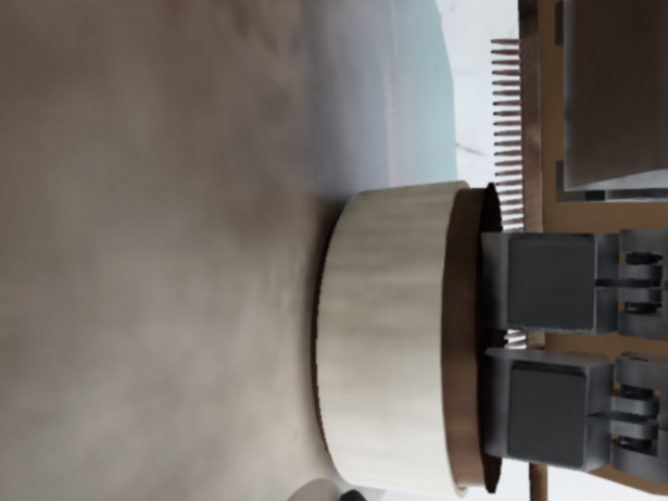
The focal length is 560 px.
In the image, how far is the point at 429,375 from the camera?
126 mm

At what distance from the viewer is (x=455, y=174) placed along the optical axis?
1.236ft

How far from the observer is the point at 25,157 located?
0.215ft

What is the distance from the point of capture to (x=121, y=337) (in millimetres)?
80

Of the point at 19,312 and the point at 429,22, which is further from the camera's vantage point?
the point at 429,22

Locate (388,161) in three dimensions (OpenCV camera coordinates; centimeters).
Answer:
(2.1, -3.4, 21.6)

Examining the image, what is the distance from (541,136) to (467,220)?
0.066m

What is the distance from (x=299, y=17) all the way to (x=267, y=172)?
4.5 cm

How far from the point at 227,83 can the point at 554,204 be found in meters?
0.124

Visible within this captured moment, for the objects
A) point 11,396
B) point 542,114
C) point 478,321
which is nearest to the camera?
point 11,396

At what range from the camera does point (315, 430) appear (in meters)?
0.145

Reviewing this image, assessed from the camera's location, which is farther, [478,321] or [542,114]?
[542,114]

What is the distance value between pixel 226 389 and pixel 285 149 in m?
0.057

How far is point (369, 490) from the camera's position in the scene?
0.614 ft

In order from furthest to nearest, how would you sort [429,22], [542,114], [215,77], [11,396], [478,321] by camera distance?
1. [429,22]
2. [542,114]
3. [478,321]
4. [215,77]
5. [11,396]

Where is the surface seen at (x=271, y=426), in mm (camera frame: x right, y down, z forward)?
(-14, 38, 122)

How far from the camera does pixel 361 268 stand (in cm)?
13.7

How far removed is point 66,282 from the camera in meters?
0.071

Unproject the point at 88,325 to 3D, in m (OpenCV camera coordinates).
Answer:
(-0.032, 0.010, 0.074)

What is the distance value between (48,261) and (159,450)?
1.41 inches

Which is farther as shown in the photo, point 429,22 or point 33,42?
point 429,22

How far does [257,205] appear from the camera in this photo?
11.8 centimetres
